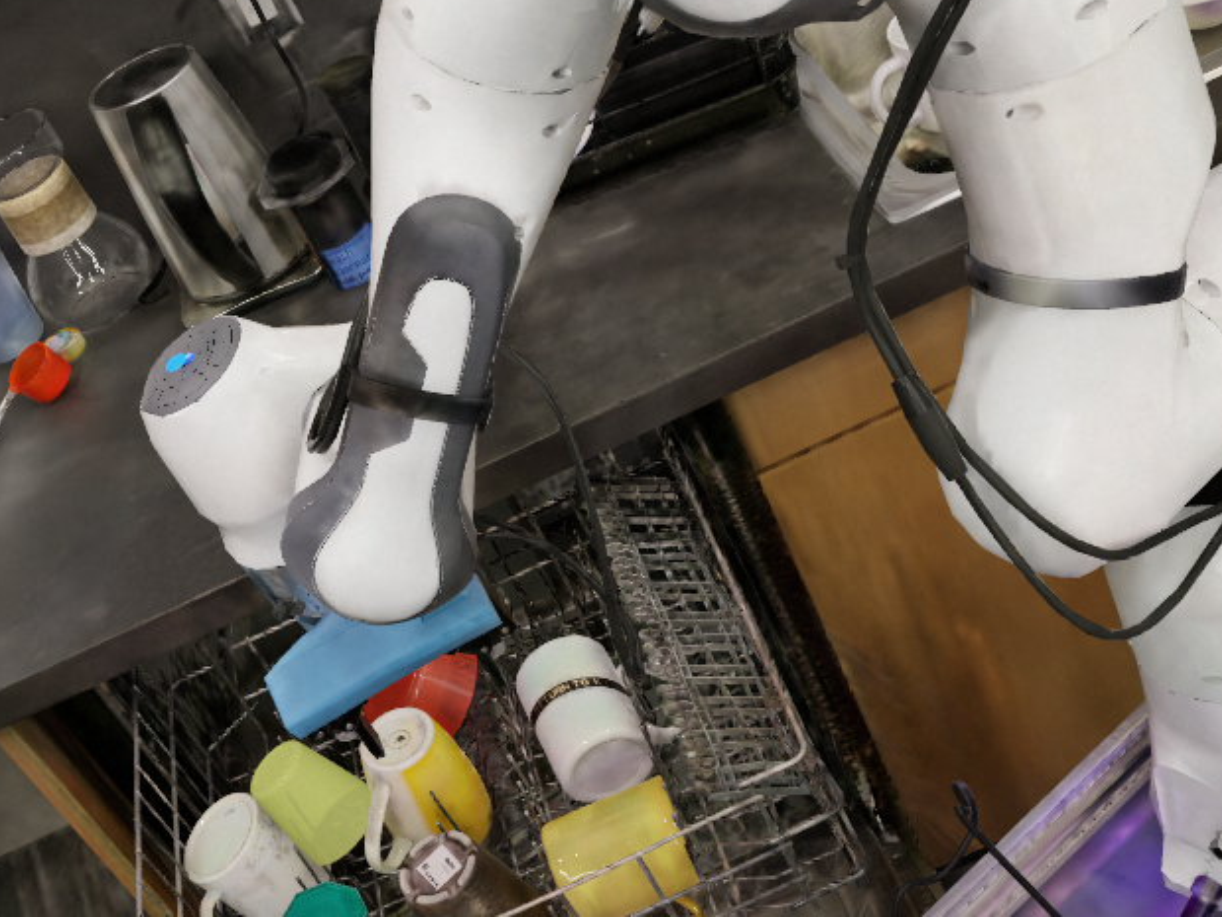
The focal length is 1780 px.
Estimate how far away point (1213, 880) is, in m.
0.952
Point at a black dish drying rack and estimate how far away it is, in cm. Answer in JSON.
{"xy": [753, 109], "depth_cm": 161.0}
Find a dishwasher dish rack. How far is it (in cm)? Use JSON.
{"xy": [485, 740], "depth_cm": 158.6}
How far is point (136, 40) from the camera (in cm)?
182.2
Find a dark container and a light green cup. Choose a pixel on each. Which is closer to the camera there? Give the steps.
Dark container: at (334, 237), depth ≈ 167.9 cm
Light green cup: at (304, 795), depth ≈ 143.2 cm
Compare the depths: 143.2 < 167.9
Closer to the camera: light green cup
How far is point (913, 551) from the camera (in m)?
1.594
